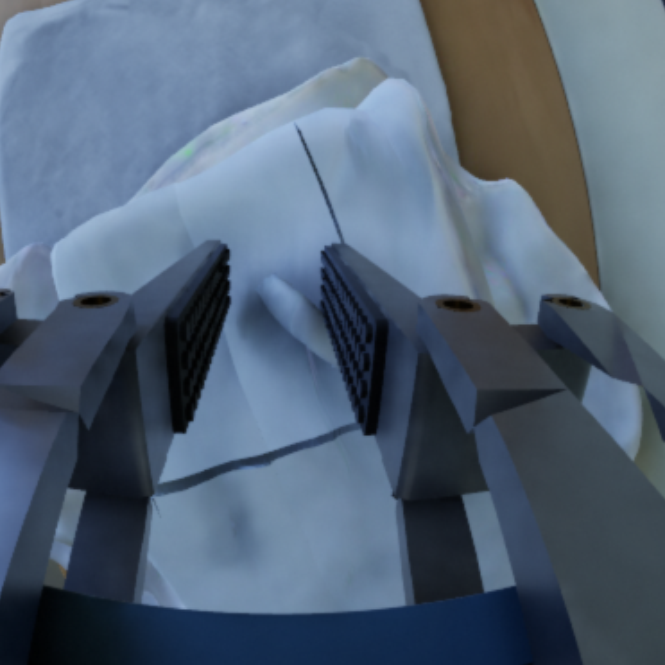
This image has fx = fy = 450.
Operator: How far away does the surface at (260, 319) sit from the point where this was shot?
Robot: About 135 mm
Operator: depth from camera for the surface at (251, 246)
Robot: About 136 mm
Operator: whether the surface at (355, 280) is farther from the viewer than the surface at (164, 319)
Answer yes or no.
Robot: Yes
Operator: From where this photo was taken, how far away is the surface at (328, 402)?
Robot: About 140 mm
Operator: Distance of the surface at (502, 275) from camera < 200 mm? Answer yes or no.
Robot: No
